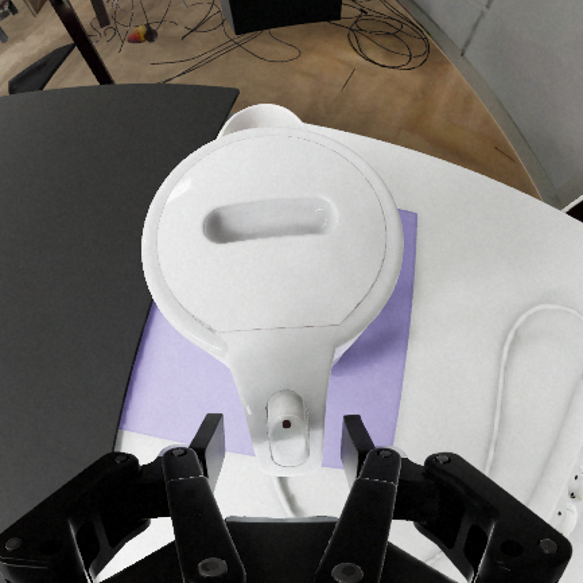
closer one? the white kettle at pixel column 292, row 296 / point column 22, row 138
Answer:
the white kettle at pixel column 292, row 296
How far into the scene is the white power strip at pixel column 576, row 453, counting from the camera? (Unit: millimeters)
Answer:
262mm
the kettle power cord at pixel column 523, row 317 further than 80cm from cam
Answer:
no
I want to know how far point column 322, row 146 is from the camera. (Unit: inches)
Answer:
6.9in
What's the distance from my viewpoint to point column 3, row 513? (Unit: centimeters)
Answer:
26.8cm
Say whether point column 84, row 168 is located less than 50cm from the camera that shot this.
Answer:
yes
